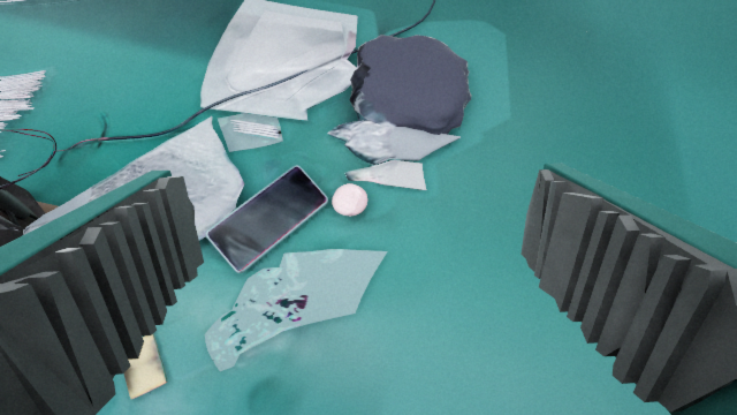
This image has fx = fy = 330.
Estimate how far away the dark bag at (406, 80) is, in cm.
55.4
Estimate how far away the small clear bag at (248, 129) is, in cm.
52.7
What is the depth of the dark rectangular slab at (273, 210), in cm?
45.6
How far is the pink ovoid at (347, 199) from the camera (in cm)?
48.5
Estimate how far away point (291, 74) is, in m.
0.57
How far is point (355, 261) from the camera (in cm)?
46.7
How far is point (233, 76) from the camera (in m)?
0.56
